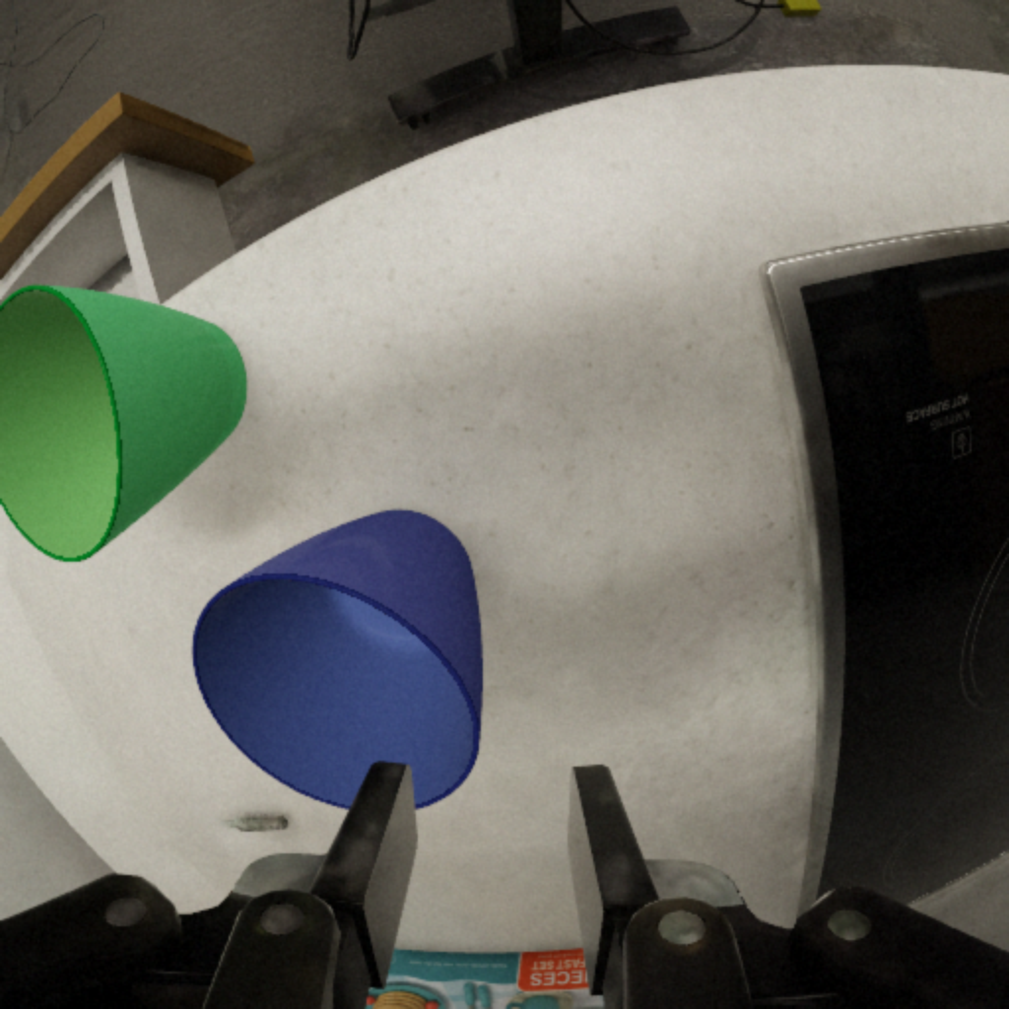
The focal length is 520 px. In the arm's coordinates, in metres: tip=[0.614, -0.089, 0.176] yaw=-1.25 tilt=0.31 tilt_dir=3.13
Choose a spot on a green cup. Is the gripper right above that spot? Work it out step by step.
Green cup: at (152, 373)
Going straight down, the gripper lands at: (526, 563)
Gap right in the picture ≈ -0.091 m
Gap up in the picture ≈ 0.075 m
Picture right, in the arm's axes = (cos(yaw), sin(yaw)) = (cos(-1.25), sin(-1.25)) = (0.315, -0.949)
Picture up, in the arm's axes = (-sin(yaw), cos(yaw)) = (0.949, 0.315)
Move = gap right × picture right + gap up × picture up = -0.091 × (0.315, -0.949) + 0.075 × (0.949, 0.315) = (0.043, 0.110) m
New position = tip + move = (0.614, -0.089) + (0.043, 0.110) = (0.657, 0.021) m
Length of the move = √(0.043² + 0.110²) = 0.118 m
Lined up (within 0.02 m)? 0.118 ≥ 0.02, so no
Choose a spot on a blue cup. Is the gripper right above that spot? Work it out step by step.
Blue cup: at (330, 609)
Going straight down, the gripper lands at: (526, 563)
Gap right in the picture ≈ -0.070 m
Gap up in the picture ≈ -0.016 m
Picture right, in the arm's axes = (cos(yaw), sin(yaw)) = (cos(-1.25), sin(-1.25)) = (0.315, -0.949)
Picture up, in the arm's axes = (-sin(yaw), cos(yaw)) = (0.949, 0.315)
Move = gap right × picture right + gap up × picture up = -0.070 × (0.315, -0.949) + (-0.016) × (0.949, 0.315) = (-0.037, 0.061) m
New position = tip + move = (0.614, -0.089) + (-0.037, 0.061) = (0.577, -0.028) m
Length of the move = √((-0.037)² + 0.061²) = 0.071 m
Lined up (within 0.02 m)? 0.071 ≥ 0.02, so no
